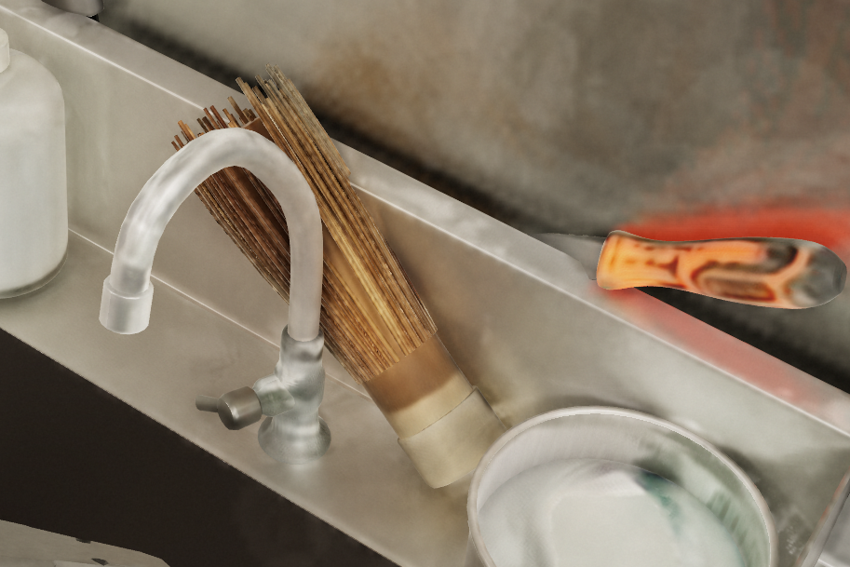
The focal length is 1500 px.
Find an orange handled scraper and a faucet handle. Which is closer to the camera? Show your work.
Orange handled scraper: at (801, 279), depth ≈ 73.2 cm
Faucet handle: at (246, 403), depth ≈ 86.1 cm
Compare the depths: 73.2 < 86.1
Closer: orange handled scraper
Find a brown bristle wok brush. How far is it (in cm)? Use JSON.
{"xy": [398, 336], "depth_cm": 85.2}
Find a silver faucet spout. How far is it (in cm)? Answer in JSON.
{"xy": [239, 145], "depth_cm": 70.2}
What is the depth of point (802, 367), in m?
0.80
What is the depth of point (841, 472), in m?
0.78
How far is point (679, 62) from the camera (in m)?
0.75
